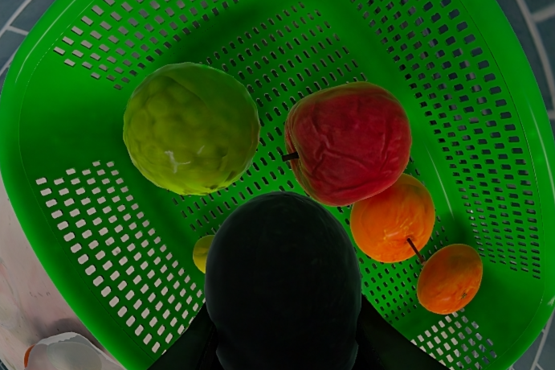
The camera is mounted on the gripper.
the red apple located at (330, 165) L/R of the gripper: right
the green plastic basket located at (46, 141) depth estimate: 110 millimetres
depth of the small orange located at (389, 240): 138 millimetres
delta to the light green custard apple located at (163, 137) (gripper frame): left: 51 millimetres, then up: 51 millimetres, then forward: 36 millimetres
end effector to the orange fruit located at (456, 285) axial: 20 millimetres
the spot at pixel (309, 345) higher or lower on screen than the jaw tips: lower
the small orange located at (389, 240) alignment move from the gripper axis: right: 65 millimetres, then down: 15 millimetres
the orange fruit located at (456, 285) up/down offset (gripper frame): down: 54 millimetres
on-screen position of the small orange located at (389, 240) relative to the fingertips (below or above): above
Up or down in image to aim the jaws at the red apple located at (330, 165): up
